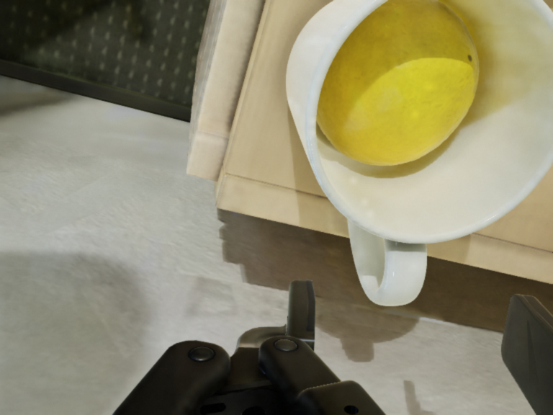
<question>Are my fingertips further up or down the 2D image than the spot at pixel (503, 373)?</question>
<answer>Up</answer>
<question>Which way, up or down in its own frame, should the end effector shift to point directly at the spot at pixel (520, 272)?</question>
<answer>Down</answer>
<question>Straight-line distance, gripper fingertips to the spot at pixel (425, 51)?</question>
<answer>Approximately 3.7 in</answer>
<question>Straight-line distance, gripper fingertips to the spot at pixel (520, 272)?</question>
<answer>Approximately 7.4 in</answer>
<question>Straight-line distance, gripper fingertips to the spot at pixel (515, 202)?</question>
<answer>Approximately 2.4 in</answer>
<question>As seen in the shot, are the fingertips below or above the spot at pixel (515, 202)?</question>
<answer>Below</answer>
